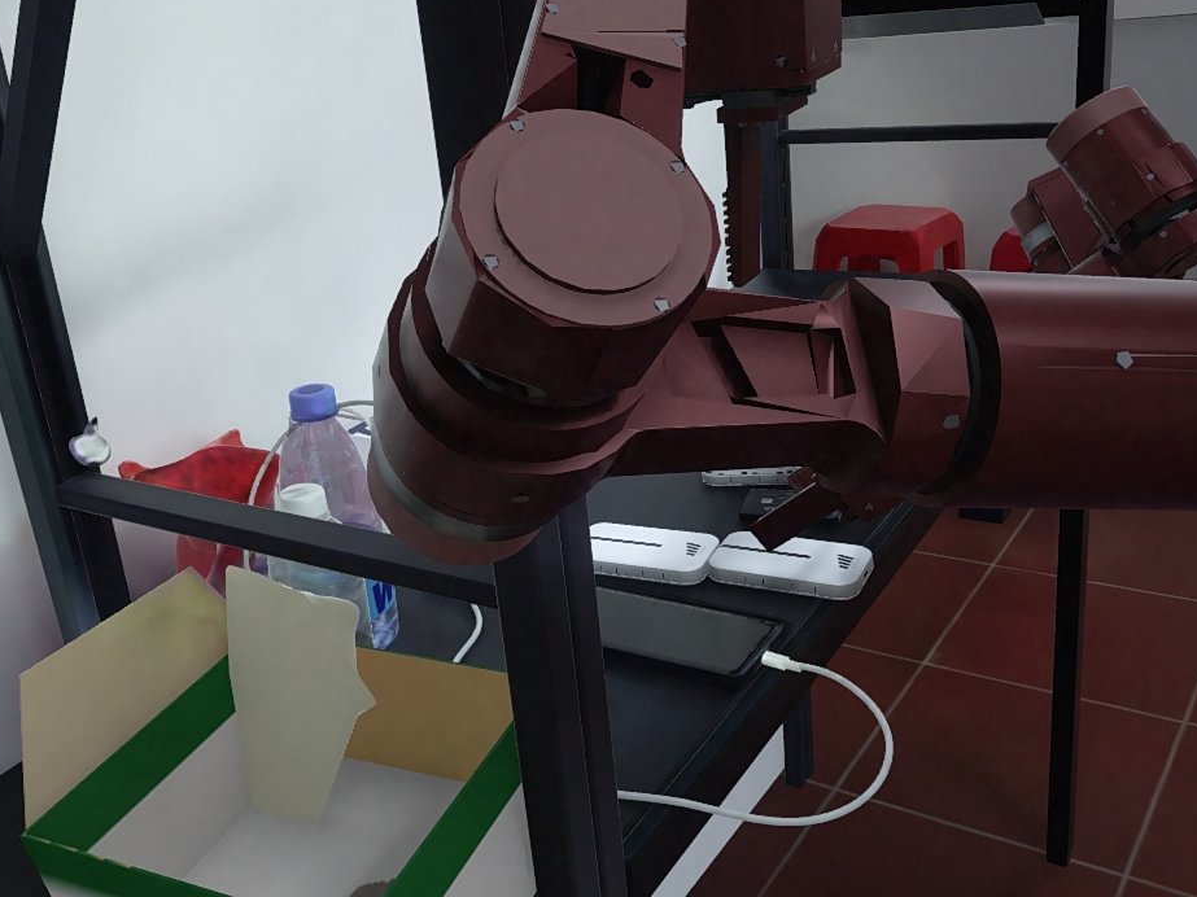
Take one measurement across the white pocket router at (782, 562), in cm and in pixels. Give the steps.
Physical span ≈ 10.8 cm
Edges: (713, 554), (868, 574)
Span in the image = √((868 - 713)² + (574 - 554)²) = 156 px
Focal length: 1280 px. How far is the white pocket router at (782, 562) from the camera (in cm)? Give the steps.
Distance from the camera = focal length × physical span / span in the image = 1280 × 10.8 / 156 = 88.6 cm
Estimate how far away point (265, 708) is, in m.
0.727
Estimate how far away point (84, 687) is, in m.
0.680
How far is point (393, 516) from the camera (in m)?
0.412
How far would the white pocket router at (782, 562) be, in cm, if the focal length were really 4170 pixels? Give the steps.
Distance from the camera = focal length × physical span / span in the image = 4170 × 10.8 / 156 = 288.7 cm
